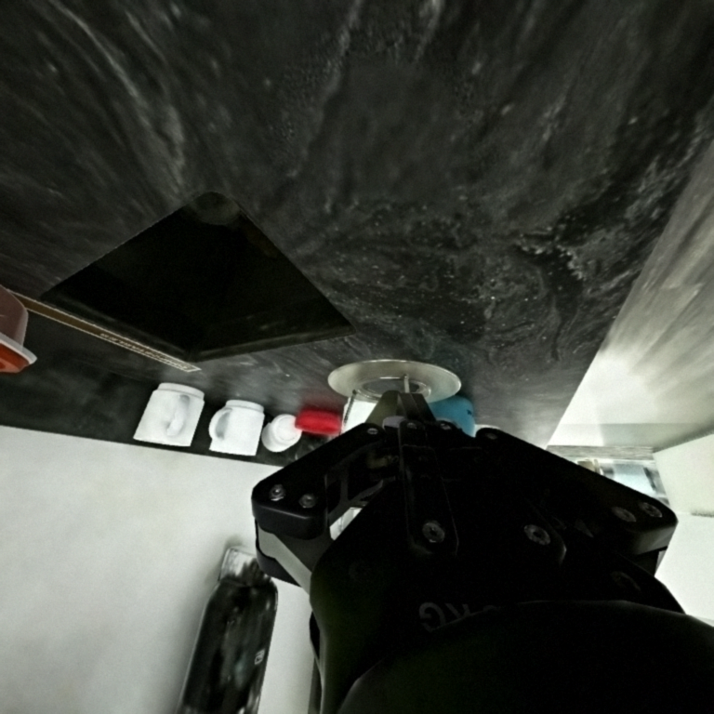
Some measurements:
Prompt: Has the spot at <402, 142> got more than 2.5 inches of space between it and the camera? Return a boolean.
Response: True

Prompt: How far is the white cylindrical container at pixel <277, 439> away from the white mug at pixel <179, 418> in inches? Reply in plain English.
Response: Measured in 3D, the distance from the white cylindrical container at pixel <277, 439> to the white mug at pixel <179, 418> is 7.2 inches.

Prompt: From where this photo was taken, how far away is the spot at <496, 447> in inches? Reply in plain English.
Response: The estimated depth of the spot at <496, 447> from the camera is 4.3 inches.

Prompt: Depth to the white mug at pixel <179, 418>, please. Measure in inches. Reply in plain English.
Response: Looking through the camera, the white mug at pixel <179, 418> is about 15.7 inches away.

